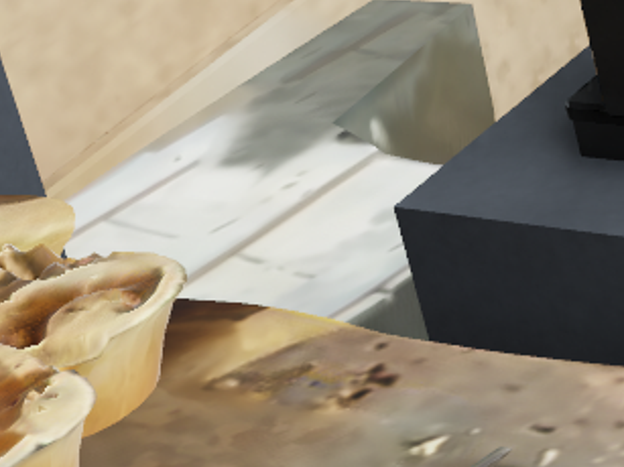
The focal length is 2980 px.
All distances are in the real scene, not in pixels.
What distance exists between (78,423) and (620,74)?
0.236m

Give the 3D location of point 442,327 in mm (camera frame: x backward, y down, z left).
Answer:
(-878, 28, -38)

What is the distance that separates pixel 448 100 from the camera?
91.74 inches

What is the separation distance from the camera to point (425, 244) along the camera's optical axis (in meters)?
0.864

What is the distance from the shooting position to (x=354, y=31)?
7.728ft

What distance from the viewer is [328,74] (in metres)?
2.280

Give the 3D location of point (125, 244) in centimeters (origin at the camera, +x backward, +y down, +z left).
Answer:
(-205.3, 0.8, 12.9)

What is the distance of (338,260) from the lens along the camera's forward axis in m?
1.958

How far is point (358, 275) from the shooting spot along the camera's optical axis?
6.340ft

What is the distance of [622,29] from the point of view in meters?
0.820

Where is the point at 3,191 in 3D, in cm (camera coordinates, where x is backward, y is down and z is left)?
(-118.7, -1.7, 12.3)

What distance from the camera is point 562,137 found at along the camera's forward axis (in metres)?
0.876

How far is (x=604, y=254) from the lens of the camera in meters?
0.820
